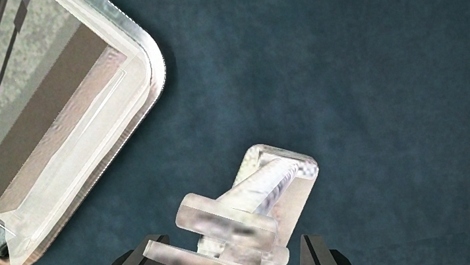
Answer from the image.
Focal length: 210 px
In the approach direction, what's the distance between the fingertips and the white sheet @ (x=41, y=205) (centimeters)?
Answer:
~9.6 cm
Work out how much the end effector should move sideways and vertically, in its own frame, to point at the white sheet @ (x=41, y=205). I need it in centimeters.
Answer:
17.2 cm to the left / 2.2 cm down
